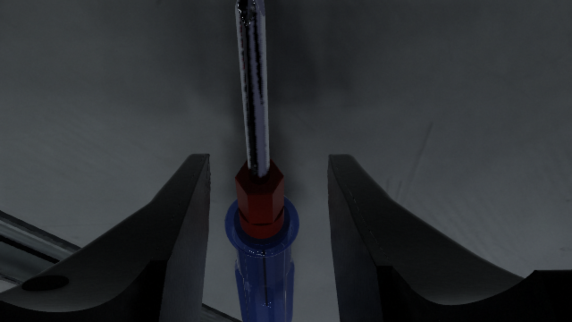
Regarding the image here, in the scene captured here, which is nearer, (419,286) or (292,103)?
(419,286)

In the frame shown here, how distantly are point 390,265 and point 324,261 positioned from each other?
0.165 m

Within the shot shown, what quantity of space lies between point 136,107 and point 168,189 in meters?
0.052

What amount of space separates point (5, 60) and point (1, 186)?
61 millimetres

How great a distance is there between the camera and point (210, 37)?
0.147 m

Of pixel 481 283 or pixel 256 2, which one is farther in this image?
pixel 256 2

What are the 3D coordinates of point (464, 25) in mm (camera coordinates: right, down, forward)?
(41, -32, 145)

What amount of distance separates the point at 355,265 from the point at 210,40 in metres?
0.069

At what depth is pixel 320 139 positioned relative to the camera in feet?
0.595

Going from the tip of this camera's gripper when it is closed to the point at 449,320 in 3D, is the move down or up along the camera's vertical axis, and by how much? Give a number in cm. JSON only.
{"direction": "down", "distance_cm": 1.6}

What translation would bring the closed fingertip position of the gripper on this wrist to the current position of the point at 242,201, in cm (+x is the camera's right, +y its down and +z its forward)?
(-0.7, 1.3, 3.0)

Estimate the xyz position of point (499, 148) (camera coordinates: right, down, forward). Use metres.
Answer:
(0.064, -0.004, 0.187)

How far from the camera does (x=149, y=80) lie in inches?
6.25

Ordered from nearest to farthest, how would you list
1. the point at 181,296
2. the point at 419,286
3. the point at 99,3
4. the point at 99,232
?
the point at 419,286, the point at 181,296, the point at 99,3, the point at 99,232

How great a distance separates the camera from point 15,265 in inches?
10.10

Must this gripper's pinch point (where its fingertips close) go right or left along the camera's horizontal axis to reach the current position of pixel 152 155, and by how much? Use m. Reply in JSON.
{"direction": "left", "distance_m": 0.035}

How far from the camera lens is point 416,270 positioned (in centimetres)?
8.4

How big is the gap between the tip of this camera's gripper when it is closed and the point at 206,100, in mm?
27

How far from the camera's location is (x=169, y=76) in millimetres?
157

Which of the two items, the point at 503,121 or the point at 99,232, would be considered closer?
the point at 503,121

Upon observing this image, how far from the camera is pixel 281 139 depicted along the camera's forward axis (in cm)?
18.1

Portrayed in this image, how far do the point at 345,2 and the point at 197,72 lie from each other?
0.137 feet

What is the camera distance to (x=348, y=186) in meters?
0.123

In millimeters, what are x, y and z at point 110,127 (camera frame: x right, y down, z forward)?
(-49, -9, 174)

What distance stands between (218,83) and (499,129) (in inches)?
3.20

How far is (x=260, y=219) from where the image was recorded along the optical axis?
0.599 ft

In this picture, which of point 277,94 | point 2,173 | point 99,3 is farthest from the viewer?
point 2,173
